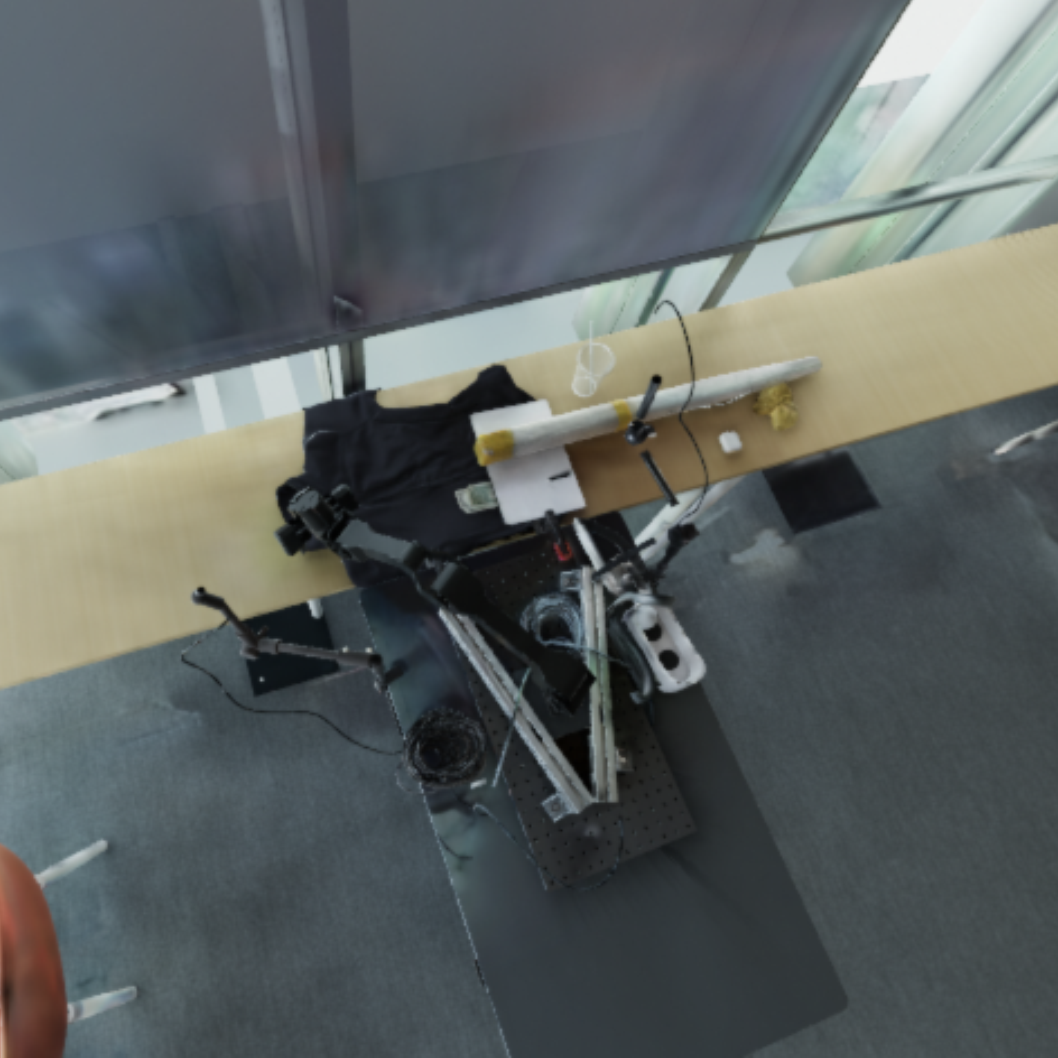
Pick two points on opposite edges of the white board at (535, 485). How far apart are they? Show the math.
Real size: about 20.2 cm
Endpoints: (495, 496), (576, 475)
Size in pixels = sqrt((576 - 495)^2 + (496 - 475)^2) = 84 px
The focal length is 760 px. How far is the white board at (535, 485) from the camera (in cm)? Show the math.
Depth = focal length * real size / size in pixels = 760 * 20.2 / 84 = 182.8 cm
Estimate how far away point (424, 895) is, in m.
2.119
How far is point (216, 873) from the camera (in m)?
2.111
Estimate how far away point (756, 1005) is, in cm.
133.7
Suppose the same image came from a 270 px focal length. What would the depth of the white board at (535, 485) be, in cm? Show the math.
Depth = focal length * real size / size in pixels = 270 * 20.2 / 84 = 64.9 cm
